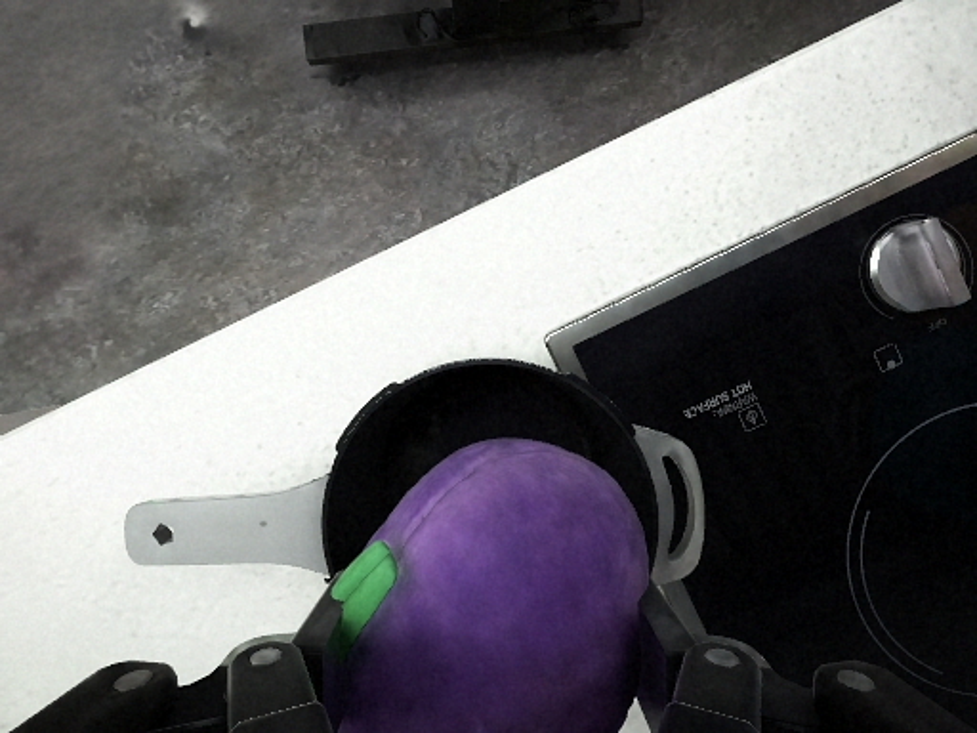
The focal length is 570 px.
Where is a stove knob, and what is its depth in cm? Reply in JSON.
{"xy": [903, 277], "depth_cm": 25.5}
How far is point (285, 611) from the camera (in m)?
0.273
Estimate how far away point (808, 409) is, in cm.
26.4
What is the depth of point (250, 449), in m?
0.270
